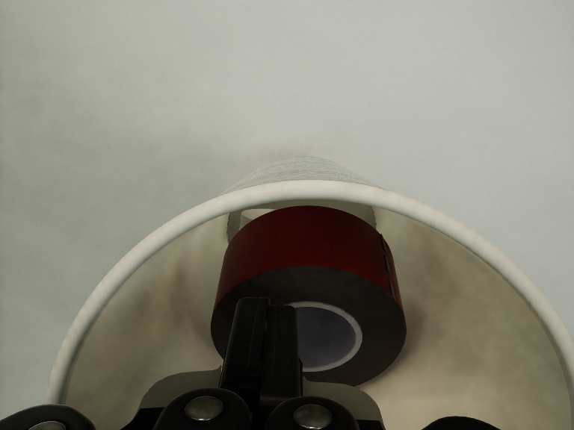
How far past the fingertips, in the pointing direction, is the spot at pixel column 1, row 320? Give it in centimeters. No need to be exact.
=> 10 centimeters
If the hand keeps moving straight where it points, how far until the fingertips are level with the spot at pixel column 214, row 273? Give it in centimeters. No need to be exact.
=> 7 centimeters
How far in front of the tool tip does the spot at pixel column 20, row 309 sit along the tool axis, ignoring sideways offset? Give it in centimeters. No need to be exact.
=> 10 centimeters
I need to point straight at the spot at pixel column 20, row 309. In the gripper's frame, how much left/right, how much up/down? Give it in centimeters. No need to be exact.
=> 11 centimeters to the left, then 4 centimeters down
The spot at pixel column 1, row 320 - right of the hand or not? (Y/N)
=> N
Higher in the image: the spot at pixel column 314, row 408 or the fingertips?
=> the fingertips
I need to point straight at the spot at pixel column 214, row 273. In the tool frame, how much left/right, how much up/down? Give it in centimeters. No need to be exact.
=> 2 centimeters to the left, then 1 centimeter down
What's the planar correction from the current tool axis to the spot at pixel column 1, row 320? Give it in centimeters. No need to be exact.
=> 12 centimeters to the left, then 5 centimeters down
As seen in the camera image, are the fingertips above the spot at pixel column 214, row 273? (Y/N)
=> N
